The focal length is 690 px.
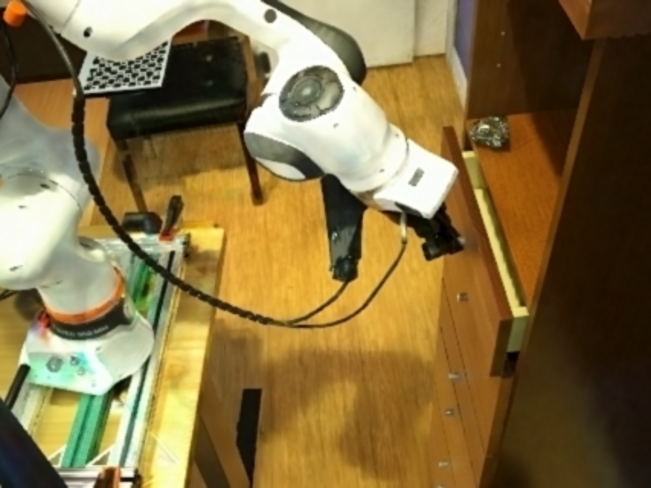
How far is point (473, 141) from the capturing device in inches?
38.19

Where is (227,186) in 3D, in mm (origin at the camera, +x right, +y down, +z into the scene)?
(-365, -214, 2586)

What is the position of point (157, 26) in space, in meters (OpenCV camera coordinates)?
(-0.167, -0.217, 0.688)

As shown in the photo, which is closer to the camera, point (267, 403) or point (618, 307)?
point (618, 307)

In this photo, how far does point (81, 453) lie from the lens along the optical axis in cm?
104.6

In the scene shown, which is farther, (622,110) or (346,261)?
(346,261)

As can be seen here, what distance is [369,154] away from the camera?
72.2 cm

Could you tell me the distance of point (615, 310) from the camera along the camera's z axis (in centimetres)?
76.3

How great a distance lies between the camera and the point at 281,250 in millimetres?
2349

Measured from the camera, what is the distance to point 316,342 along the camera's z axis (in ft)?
6.85

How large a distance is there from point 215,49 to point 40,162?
5.141 ft

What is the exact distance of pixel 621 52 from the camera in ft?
1.70

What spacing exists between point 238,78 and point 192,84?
0.485 feet

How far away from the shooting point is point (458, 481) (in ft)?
4.37

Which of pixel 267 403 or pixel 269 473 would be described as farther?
pixel 267 403

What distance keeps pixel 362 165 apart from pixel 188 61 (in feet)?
5.71

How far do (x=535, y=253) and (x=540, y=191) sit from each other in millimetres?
108
